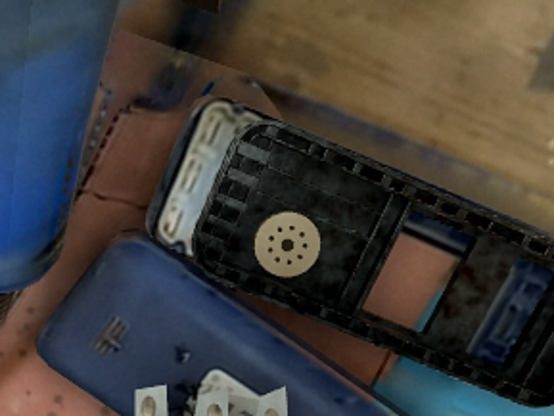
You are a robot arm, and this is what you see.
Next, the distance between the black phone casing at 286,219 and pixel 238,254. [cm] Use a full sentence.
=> Pixel 238,254 lies at a distance from the black phone casing at 286,219 of about 1.6 centimetres.
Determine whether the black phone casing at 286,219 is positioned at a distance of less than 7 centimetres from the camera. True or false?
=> false
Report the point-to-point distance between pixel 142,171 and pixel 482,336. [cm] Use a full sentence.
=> The distance of pixel 142,171 from pixel 482,336 is about 10.7 centimetres.
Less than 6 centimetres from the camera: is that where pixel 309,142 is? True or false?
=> false
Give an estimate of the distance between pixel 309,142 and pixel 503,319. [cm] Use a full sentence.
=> The segment joining pixel 309,142 and pixel 503,319 has a length of 7.6 centimetres.
